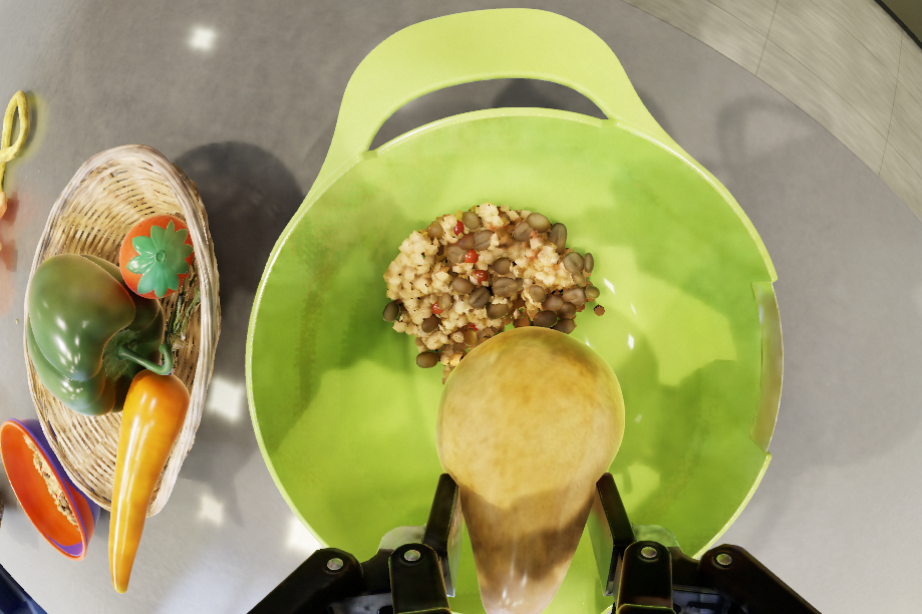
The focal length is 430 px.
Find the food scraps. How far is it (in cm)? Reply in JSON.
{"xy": [478, 293], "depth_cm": 18.8}
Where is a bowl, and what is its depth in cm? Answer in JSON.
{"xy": [70, 537], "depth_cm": 22.0}
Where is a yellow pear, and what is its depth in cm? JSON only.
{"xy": [520, 387], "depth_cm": 12.9}
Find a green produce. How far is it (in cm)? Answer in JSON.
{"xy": [87, 324], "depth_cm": 13.1}
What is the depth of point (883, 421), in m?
0.24
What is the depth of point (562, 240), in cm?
18.4
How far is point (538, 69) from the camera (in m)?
0.11
